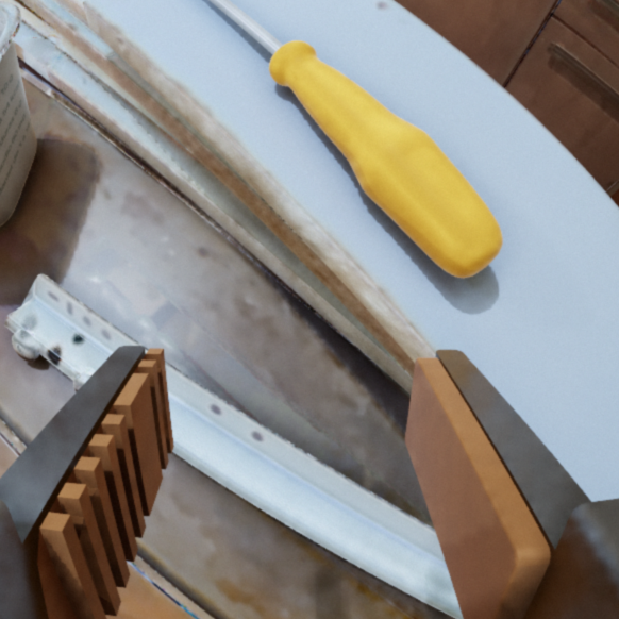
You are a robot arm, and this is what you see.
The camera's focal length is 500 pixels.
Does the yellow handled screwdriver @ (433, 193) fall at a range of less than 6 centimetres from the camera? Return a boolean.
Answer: False
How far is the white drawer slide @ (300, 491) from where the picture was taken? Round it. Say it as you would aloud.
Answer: Nineteen centimetres.
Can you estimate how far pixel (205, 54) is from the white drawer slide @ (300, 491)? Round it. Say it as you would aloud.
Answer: Seventeen centimetres.
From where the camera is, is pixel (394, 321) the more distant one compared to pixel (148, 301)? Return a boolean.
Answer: False
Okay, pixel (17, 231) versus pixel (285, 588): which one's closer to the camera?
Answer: Pixel (285, 588).
